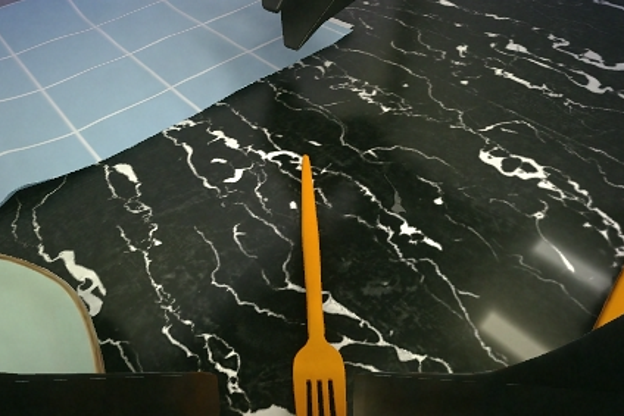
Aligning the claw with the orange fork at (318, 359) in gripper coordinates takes 1.0 centimeters to the right and 5.2 centimeters down.
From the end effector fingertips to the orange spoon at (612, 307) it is 17.3 centimeters.
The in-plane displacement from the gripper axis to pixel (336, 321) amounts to 1.9 centimeters to the right and 4.4 centimeters down.
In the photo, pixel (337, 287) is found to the right of the gripper.
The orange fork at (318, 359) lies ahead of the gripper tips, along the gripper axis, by 7.1 centimeters.
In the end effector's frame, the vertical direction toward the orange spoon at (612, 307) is down.
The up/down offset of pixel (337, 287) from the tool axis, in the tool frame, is 3.4 centimeters down.
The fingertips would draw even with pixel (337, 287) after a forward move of 10.5 centimeters.
